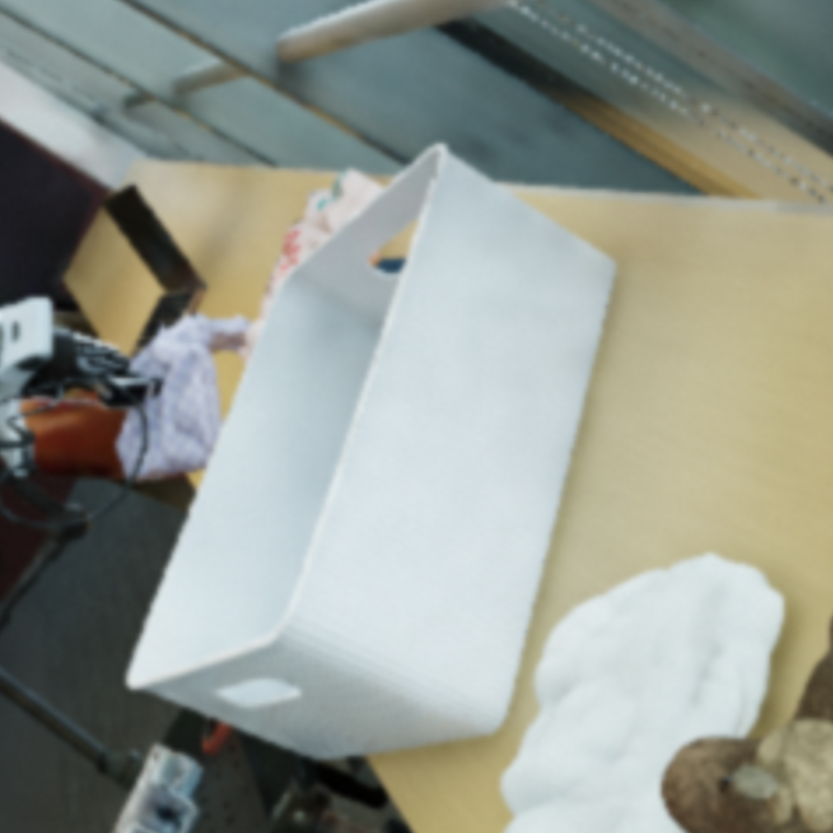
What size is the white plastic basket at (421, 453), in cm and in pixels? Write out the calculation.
Real size ≈ 42.5 cm
Opposite edges: (294, 750), (510, 192)
Apparent size = sqrt((510 - 294)^2 + (750 - 192)^2) = 598 px
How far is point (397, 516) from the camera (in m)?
0.873
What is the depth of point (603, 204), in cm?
110.3
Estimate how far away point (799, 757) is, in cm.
53.2
